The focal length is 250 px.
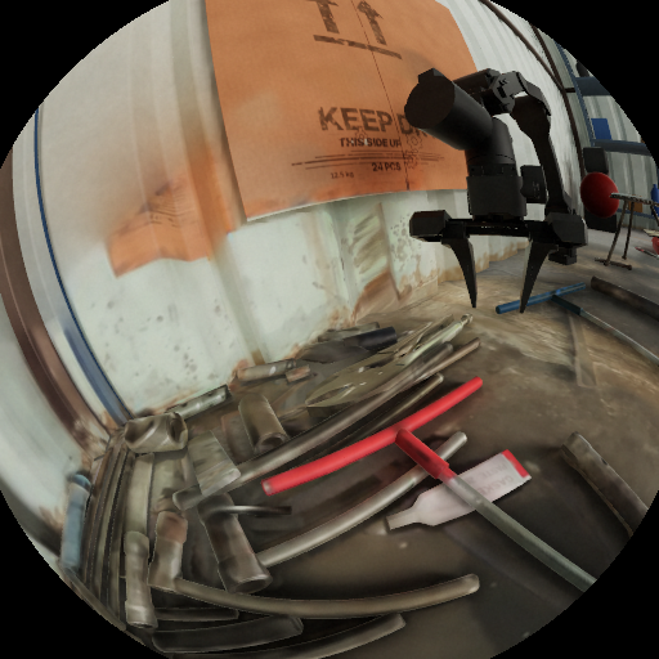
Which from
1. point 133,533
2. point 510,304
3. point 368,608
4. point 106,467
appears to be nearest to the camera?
point 368,608

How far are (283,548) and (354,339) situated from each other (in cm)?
22.5

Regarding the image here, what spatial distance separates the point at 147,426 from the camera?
187 mm

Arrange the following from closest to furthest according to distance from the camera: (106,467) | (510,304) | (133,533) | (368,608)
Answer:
(368,608) < (133,533) < (106,467) < (510,304)

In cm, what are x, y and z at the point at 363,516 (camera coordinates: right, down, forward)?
(1.9, 10.7, 11.5)

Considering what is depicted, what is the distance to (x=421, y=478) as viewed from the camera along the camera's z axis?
13.1 cm

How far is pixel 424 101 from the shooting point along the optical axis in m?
0.137

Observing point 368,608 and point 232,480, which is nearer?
point 368,608

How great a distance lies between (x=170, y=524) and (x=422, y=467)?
17.2 centimetres

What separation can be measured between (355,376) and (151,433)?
207mm

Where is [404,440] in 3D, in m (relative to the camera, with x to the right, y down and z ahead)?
(0.049, 0.072, 0.147)

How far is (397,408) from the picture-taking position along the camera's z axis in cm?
19.3

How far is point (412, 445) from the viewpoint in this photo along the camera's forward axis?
5.58 inches

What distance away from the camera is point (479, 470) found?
0.121 meters

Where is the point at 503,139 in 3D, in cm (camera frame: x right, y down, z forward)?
(17.0, -18.6, 15.5)

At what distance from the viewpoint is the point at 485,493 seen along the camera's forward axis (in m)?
0.105

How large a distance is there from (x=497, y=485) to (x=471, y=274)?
19.3 cm

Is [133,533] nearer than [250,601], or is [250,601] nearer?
[250,601]

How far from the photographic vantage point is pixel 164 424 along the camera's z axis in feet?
0.618

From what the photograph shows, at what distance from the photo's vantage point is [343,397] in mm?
198

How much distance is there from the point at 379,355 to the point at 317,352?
72 mm

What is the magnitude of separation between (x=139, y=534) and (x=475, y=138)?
412mm

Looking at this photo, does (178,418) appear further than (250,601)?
Yes
